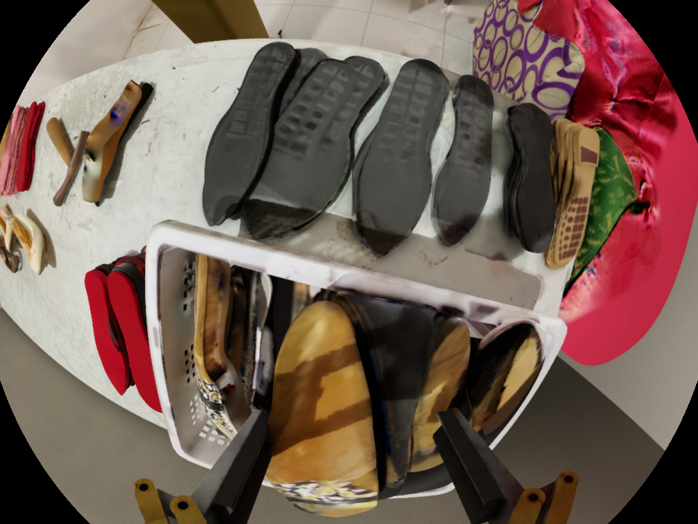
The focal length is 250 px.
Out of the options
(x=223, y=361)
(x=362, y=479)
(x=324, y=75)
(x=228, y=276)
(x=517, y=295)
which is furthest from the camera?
(x=517, y=295)

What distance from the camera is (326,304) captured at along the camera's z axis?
136 mm

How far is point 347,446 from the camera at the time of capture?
11.3 centimetres

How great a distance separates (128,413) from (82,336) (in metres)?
0.224

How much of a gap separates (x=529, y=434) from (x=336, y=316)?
3.025ft

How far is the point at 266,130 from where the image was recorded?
25.1 centimetres

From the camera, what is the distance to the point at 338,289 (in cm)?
18.3

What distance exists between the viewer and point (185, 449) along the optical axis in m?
0.232

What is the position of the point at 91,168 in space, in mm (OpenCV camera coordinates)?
(-384, -140, 219)

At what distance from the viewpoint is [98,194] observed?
0.817 feet

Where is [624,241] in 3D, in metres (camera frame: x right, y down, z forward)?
(0.548, -0.041, 0.289)

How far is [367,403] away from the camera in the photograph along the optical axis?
124 millimetres

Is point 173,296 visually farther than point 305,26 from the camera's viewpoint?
No

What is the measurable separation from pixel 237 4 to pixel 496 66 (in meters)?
0.786

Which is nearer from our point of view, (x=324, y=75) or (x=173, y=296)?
(x=173, y=296)

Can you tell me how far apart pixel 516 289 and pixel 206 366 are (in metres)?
0.431

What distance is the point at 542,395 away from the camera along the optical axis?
76.6 centimetres
